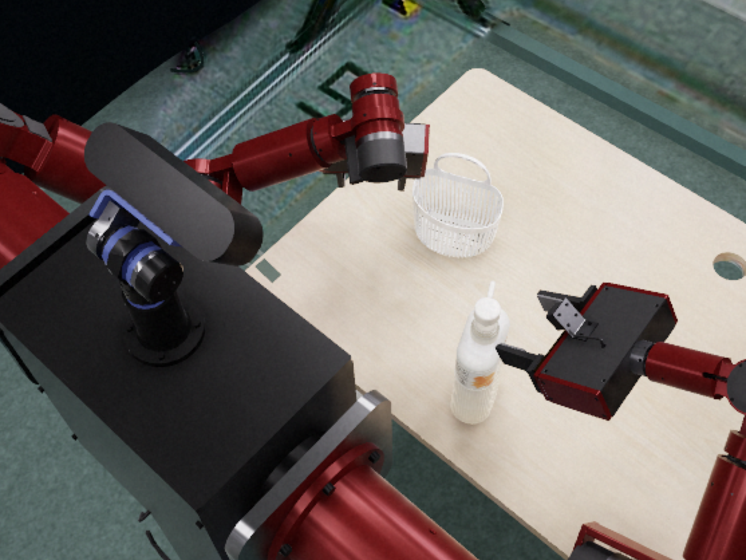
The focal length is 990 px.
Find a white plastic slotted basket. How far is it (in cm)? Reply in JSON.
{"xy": [470, 232], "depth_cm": 144.8}
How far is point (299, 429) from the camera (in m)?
0.842
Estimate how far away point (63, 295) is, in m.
0.893
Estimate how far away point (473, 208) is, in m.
1.576
